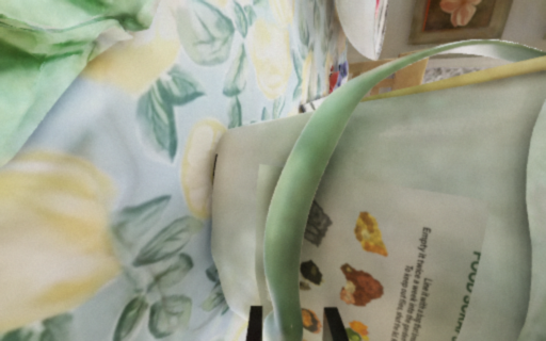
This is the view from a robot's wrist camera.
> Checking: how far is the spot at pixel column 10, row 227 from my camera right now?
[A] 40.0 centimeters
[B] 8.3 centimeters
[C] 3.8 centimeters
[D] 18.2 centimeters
[B] 8.3 centimeters
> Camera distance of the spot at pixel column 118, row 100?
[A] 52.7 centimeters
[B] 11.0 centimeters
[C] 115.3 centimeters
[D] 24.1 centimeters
[B] 11.0 centimeters
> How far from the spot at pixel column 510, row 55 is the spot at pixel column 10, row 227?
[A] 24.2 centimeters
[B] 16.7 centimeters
[A] 24.2 centimeters
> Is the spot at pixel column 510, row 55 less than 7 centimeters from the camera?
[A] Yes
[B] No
[B] No
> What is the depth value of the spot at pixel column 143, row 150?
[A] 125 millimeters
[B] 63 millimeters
[A] 125 millimeters
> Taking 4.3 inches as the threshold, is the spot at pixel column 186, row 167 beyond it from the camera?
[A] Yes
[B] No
[A] Yes
